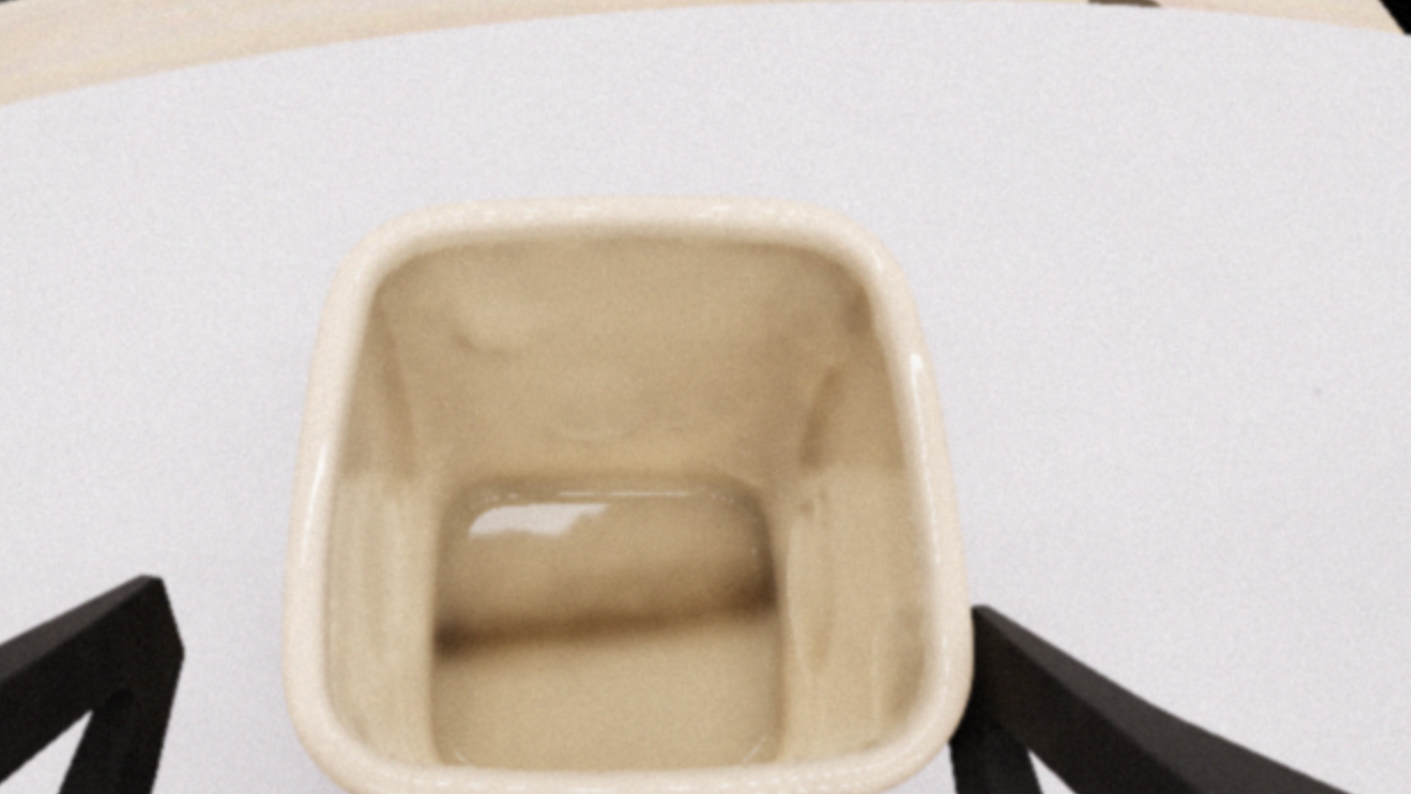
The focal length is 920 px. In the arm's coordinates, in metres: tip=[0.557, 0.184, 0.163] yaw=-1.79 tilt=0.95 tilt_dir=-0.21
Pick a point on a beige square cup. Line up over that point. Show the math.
Beige square cup: at (571, 493)
Where the gripper would land: (569, 717)
Offset right in the picture ≈ -0.002 m
Offset up in the picture ≈ 0.053 m
Picture right, in the arm's axes = (cos(yaw), sin(yaw)) = (cos(-1.79), sin(-1.79)) = (-0.217, -0.976)
Picture up, in the arm's axes = (-sin(yaw), cos(yaw)) = (0.976, -0.217)
Move = offset right × picture right + offset up × picture up = -0.002 × (-0.217, -0.976) + 0.053 × (0.976, -0.217) = (0.052, -0.010) m
Goal = tip + move = (0.557, 0.184) + (0.052, -0.010) = (0.609, 0.174) m
Length of the move = √(0.052² + (-0.010)²) = 0.053 m
Lined up before moving (within 0.02 m)? 0.053 ≥ 0.02, so no
